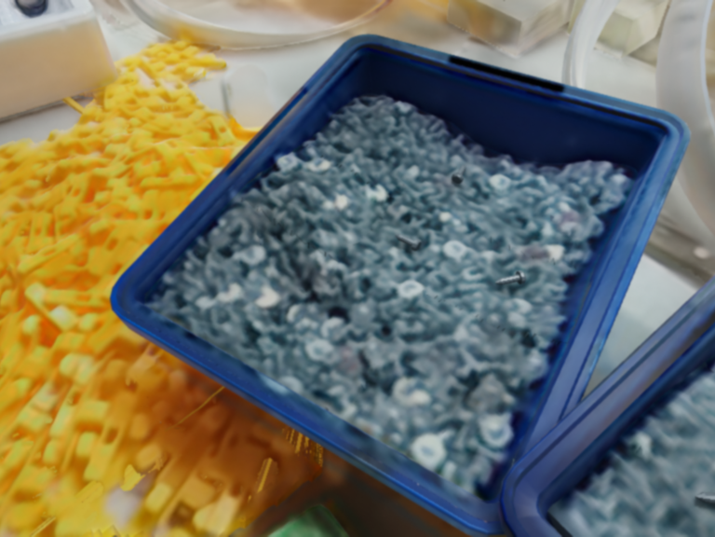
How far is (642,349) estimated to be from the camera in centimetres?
12.3

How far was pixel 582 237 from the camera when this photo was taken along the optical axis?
172 mm

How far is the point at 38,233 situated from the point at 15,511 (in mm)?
113

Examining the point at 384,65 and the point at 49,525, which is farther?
the point at 384,65

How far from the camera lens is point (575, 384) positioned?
129 mm

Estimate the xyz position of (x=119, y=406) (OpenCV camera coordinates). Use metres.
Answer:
(-0.072, 0.042, 0.171)

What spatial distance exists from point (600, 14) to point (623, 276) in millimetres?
171

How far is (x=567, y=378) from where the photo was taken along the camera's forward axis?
13.2 cm

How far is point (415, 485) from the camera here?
120 millimetres

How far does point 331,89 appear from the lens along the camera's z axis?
0.205 metres

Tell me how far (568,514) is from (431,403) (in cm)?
3.8

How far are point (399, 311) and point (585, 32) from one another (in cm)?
17.5

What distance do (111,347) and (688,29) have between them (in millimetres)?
221

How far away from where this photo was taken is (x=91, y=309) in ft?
0.632

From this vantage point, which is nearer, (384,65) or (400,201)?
(400,201)

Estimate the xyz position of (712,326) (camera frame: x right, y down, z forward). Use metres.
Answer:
(0.079, 0.013, 0.127)

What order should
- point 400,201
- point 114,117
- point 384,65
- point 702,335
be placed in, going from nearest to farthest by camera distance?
point 702,335 → point 400,201 → point 384,65 → point 114,117

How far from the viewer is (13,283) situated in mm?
204

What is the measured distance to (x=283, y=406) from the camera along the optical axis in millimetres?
133

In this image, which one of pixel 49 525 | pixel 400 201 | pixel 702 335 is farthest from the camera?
pixel 400 201

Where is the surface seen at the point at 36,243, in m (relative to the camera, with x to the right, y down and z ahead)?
(-0.124, -0.010, 0.218)

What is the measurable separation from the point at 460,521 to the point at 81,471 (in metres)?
0.110

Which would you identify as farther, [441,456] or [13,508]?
[13,508]
